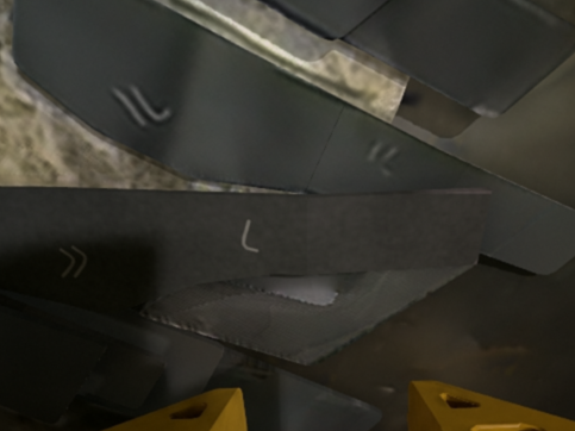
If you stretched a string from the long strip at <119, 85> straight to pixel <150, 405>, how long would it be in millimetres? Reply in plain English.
Estimated: 119 millimeters.

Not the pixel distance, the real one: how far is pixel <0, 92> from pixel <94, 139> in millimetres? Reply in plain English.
That's roughly 26 millimeters.

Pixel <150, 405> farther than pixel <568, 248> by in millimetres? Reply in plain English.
Pixel <150, 405> sits 29 millimeters further back.

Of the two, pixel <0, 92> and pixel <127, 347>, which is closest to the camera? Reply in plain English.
Pixel <0, 92> is nearer the lens.

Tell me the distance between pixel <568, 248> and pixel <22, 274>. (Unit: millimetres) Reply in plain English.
Roughly 181 millimeters.

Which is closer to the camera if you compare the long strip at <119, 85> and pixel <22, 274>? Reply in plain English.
Closer: the long strip at <119, 85>

